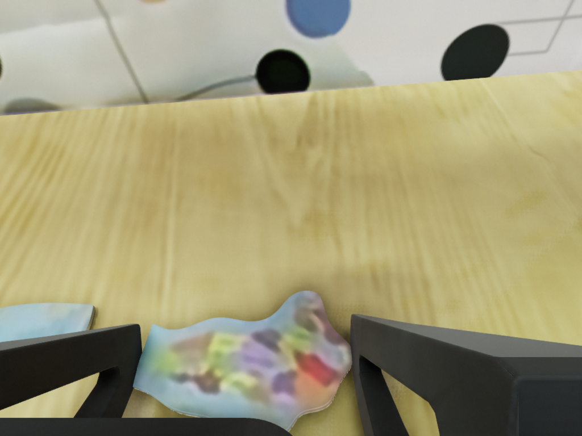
- i need the depth for the spot at (213,277)
No need to be exact.
- 0.15 m
- Estimate the distance that separates the spot at (213,277) and the spot at (26,149). No need to be exact.
- 0.14 m
- Find which of the spot at (478,96) and the spot at (228,238) lies farther from the camera.
- The spot at (478,96)
- Depth estimate for the spot at (202,434), please. No need to be exact.
- 0.03 m
- Answer this for the image: the spot at (26,149) closer to the camera than the spot at (260,349)? Return a boolean.
- False
- Distance between the spot at (260,349) and the spot at (535,258) please
No need to be exact.
- 0.12 m
- So how far away from us is the spot at (535,258) in this picture? No need to be exact.
- 0.15 m
